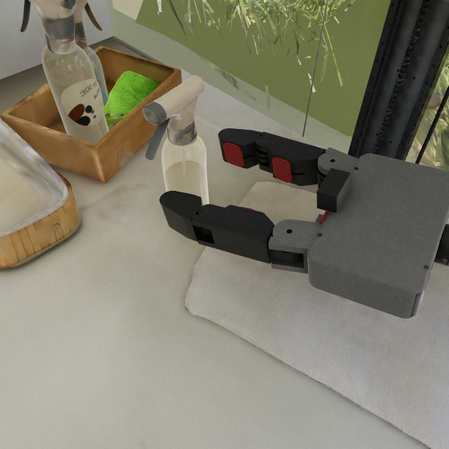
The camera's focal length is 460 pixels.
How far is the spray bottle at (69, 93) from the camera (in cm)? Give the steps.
Physical size ≈ 6.1 cm
Edges: (54, 99), (98, 84)
Size in pixels = √((98 − 54)² + (99 − 84)²) = 46 px
Distance = focal length × physical size / size in pixels = 460 × 6.1 / 46 = 61.0 cm
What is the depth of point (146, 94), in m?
0.732
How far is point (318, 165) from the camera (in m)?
0.536
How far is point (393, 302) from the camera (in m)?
0.422
